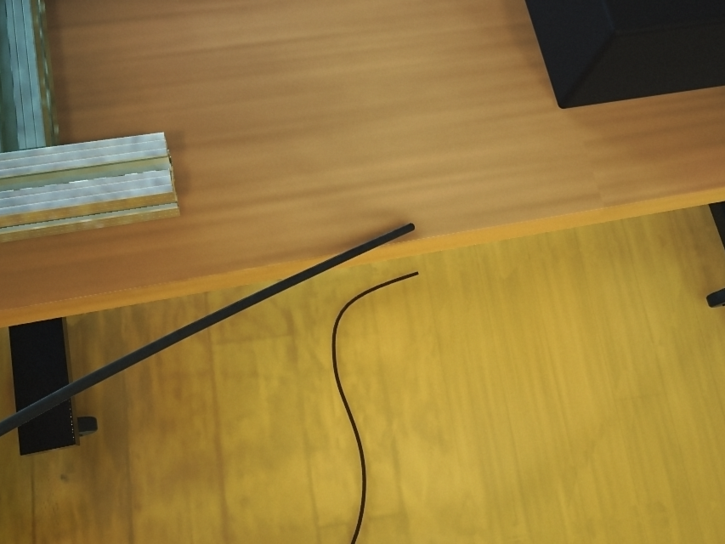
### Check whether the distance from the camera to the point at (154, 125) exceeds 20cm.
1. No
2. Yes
2.

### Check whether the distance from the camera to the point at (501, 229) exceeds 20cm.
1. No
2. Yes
2.

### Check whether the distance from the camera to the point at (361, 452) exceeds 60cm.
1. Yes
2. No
1.

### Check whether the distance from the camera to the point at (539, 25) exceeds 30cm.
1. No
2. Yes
2.

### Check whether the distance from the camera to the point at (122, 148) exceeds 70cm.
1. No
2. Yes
1.

